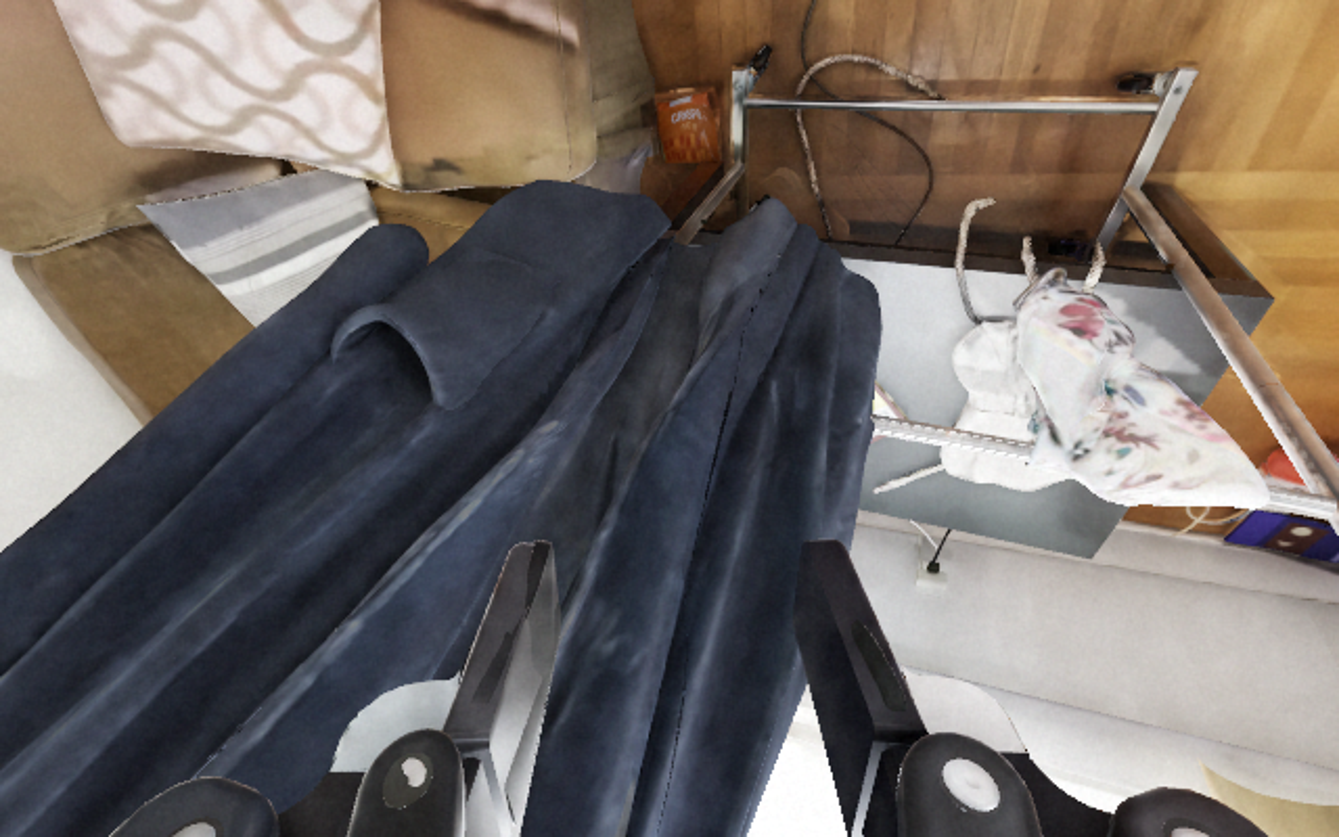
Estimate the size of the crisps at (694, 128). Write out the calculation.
Physical size: about 12.9 cm
Endpoints: (659, 132), (715, 127)
Size in pixels = sqrt((715 - 659)^2 + (132 - 127)^2) = 56 px
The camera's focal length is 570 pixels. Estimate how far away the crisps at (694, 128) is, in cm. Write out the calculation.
Depth = focal length * physical size / size in pixels = 570 * 12.9 / 56 = 131.3 cm
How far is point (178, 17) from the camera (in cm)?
78.1
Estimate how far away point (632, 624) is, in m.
0.394
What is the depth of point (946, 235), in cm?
123.4
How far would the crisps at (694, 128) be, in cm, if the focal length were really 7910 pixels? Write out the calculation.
Depth = focal length * physical size / size in pixels = 7910 * 12.9 / 56 = 1822.1 cm
